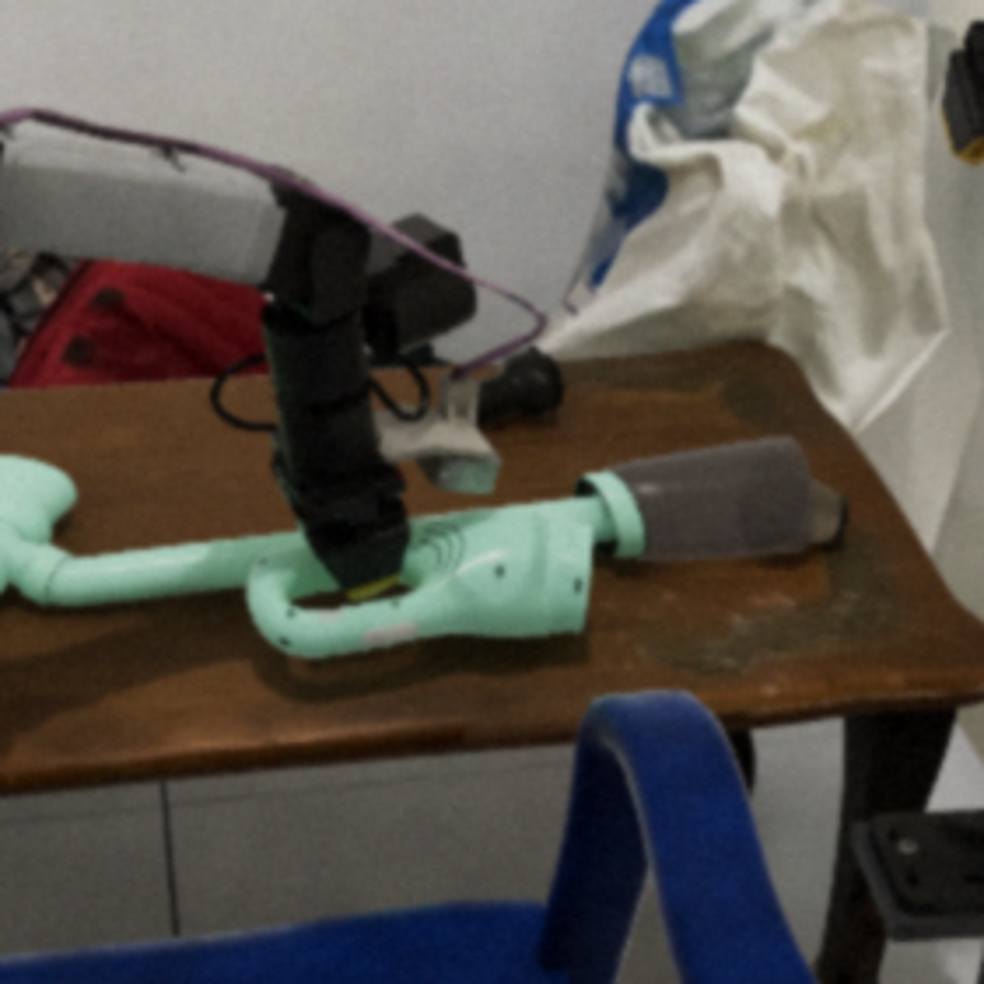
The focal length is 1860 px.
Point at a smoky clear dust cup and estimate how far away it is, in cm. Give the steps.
Pixel: (747, 513)
Endpoints: (609, 511), (815, 492)
Apparent size = sqrt((815 - 609)^2 + (511 - 492)^2) = 207 px
Real size ≈ 14.2 cm
Distance = focal length * real size / apparent size = 1860 * 14.2 / 207 = 127.6 cm
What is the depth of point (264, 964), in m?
0.948
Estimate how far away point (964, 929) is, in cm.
96.7
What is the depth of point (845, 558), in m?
1.309
